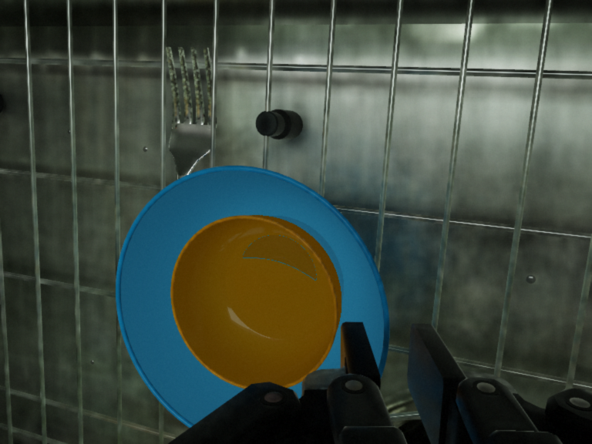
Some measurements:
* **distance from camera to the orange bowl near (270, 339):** 24.4 cm
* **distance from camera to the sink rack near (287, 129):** 24.1 cm
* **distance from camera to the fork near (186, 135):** 24.9 cm
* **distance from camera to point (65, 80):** 29.8 cm
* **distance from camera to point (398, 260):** 25.4 cm
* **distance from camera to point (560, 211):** 22.6 cm
